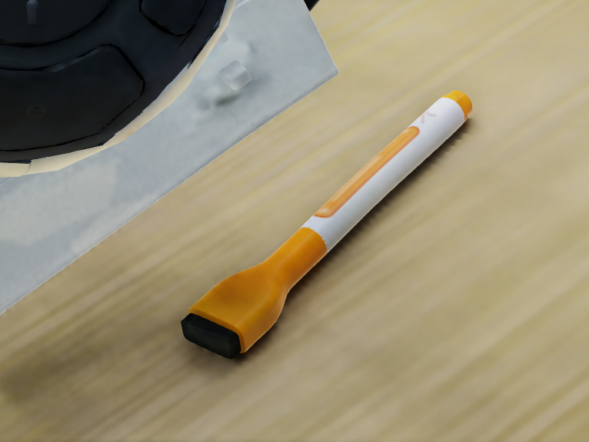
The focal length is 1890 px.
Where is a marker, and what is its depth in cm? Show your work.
Pixel: (418, 144)
Opposite edges: (376, 155), (401, 181)
Size in pixels = sqrt((401 - 376)^2 + (181 - 155)^2) = 36 px
Actual size ≈ 1.0 cm
Distance = focal length * actual size / size in pixels = 1890 * 1.0 / 36 = 52.5 cm
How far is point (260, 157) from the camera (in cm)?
56.9
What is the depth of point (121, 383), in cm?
50.1
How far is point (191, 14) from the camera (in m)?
0.30
